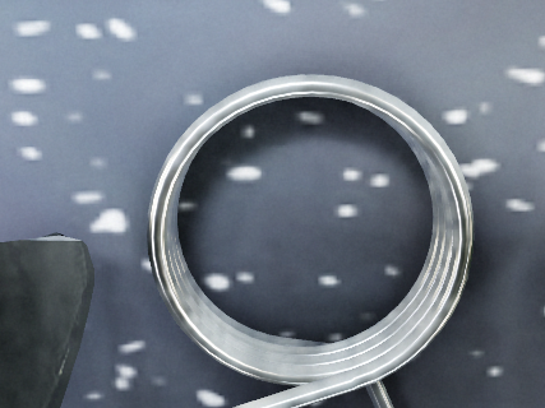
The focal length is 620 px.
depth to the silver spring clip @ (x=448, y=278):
0.111m
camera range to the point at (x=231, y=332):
0.124m
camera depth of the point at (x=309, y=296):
0.131m
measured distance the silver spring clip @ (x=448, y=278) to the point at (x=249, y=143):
0.046m
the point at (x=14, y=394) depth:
0.083m
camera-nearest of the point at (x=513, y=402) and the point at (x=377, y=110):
the point at (x=377, y=110)
